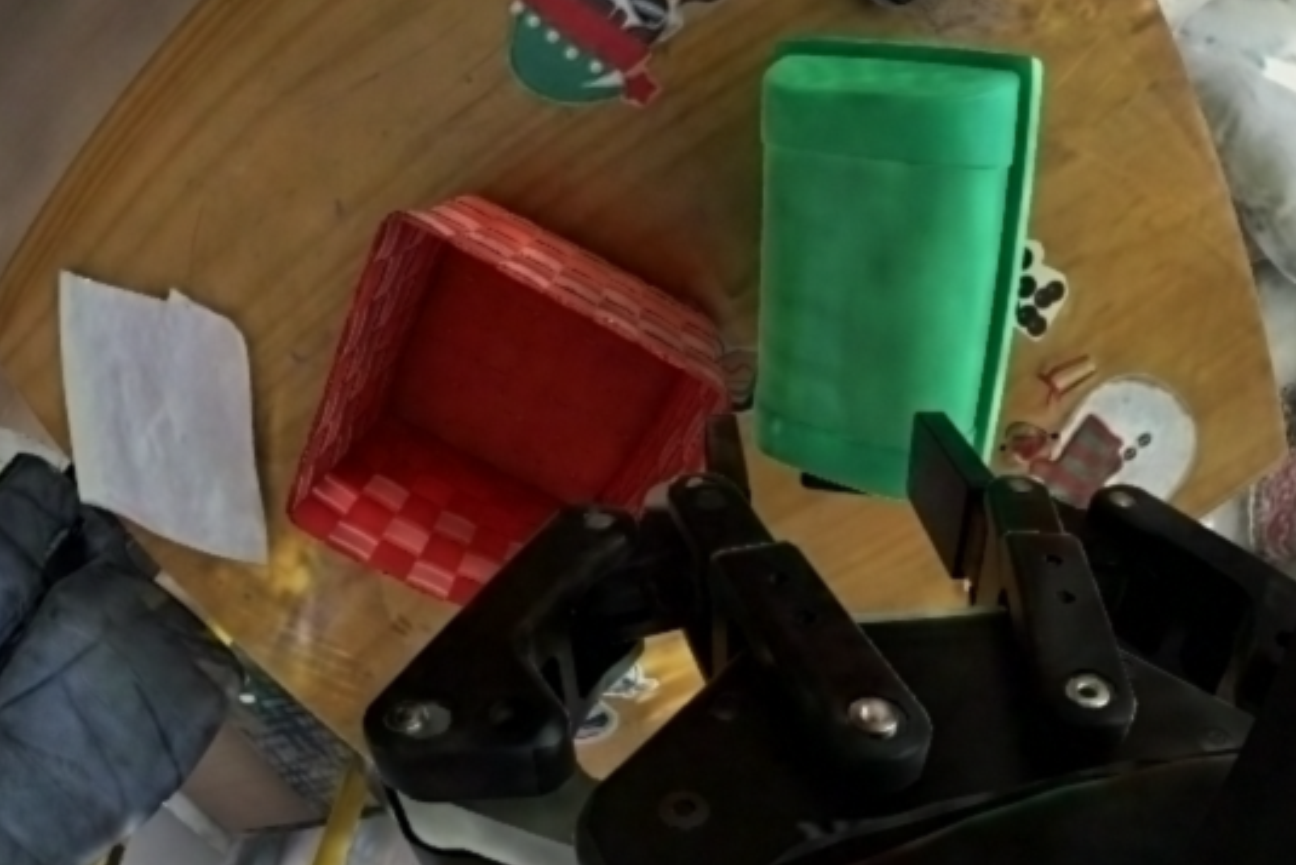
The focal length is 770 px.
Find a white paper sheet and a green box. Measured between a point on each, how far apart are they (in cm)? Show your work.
White paper sheet: at (182, 415), depth ≈ 32.9 cm
Green box: at (938, 141), depth ≈ 16.6 cm
Offset in the image plane ≈ 33.3 cm
Depth offset = 32.9 − 16.6 = 16.3 cm
Total distance = √(offset in the image plane² + depth offset²) = √(33.3² + 16.3²) = 37.1 cm
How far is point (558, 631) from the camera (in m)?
0.100
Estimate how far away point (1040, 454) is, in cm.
35.4
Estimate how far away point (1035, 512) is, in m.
0.118
